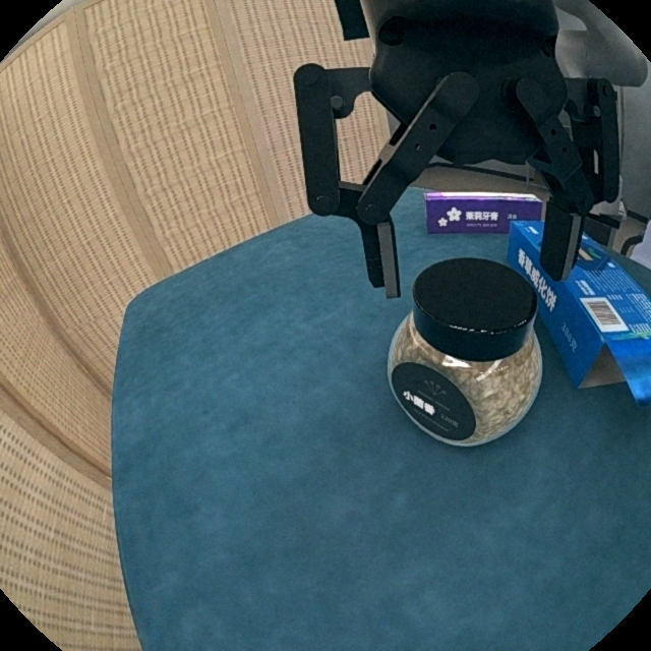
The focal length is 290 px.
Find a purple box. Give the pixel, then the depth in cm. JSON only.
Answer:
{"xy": [445, 213], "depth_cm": 38.1}

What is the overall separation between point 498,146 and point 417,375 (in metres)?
0.117

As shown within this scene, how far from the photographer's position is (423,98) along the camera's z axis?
0.241 feet

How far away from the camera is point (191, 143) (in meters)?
0.683

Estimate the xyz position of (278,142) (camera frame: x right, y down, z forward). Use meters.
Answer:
(-0.152, -0.588, 0.793)

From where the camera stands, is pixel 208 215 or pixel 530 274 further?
pixel 208 215

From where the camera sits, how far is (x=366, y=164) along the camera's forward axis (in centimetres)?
95.1

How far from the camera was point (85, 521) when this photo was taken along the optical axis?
367 millimetres

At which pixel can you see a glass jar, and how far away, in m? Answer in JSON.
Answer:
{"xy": [494, 395], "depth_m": 0.117}

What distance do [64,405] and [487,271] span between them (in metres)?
0.897

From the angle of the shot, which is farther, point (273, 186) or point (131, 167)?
point (273, 186)

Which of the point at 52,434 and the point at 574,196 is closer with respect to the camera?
the point at 574,196

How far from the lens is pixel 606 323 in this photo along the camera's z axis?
13.7cm

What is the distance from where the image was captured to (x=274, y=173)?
84.2cm

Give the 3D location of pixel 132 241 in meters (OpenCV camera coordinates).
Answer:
(-0.610, -0.266, 0.745)

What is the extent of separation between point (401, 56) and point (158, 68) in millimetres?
943

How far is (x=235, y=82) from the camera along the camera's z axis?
0.626 meters

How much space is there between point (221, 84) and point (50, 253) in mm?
761

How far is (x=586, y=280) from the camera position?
0.175 m
